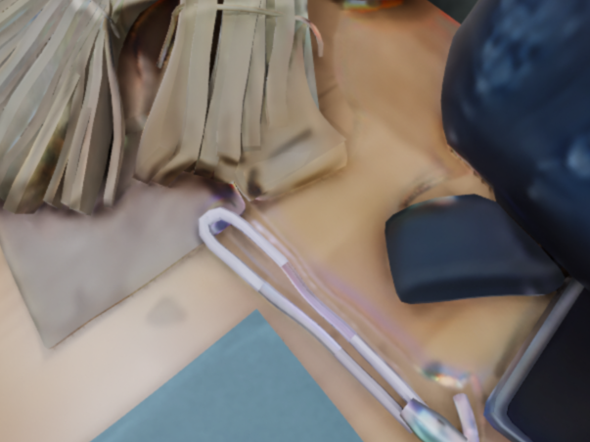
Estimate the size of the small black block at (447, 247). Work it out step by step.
Actual size: about 5.9 cm
Endpoints: (387, 252), (536, 242)
Size in pixels = sqrt((536 - 387)^2 + (252 - 242)^2) = 149 px
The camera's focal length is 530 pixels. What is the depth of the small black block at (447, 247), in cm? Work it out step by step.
Depth = focal length * actual size / size in pixels = 530 * 5.9 / 149 = 21.0 cm
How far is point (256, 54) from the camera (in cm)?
21.7
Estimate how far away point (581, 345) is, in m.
0.195
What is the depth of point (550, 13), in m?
0.187
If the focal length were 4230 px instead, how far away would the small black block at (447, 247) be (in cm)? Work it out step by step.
Depth = focal length * actual size / size in pixels = 4230 * 5.9 / 149 = 167.5 cm
